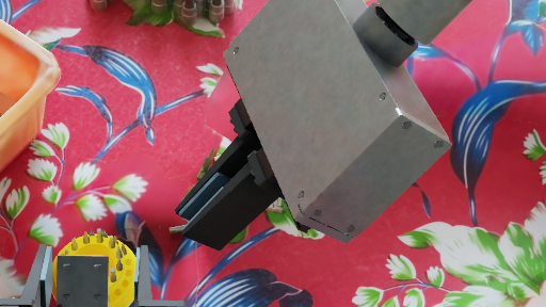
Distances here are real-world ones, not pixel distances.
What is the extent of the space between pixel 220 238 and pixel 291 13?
5.61 inches

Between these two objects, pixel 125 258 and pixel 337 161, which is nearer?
pixel 337 161

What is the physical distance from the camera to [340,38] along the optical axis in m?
0.621

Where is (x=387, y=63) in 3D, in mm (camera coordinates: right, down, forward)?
(63, -50, 619)

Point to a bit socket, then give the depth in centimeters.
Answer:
(191,13), 79.9 centimeters

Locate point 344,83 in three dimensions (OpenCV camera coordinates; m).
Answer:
(0.039, -0.038, 0.605)

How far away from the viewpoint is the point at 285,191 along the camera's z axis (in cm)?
60.8

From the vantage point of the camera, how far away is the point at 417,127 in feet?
1.885

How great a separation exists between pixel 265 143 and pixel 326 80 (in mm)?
52

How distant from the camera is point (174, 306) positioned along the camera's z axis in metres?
0.621

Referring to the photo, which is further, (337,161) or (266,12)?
(266,12)

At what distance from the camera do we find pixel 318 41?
63.5 centimetres

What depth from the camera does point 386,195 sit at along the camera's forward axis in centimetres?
60.3

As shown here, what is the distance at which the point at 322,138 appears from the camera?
23.70 inches

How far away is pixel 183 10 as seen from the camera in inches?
31.43

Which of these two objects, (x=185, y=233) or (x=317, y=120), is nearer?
(x=317, y=120)

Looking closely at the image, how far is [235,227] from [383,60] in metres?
0.141

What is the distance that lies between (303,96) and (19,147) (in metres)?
0.214
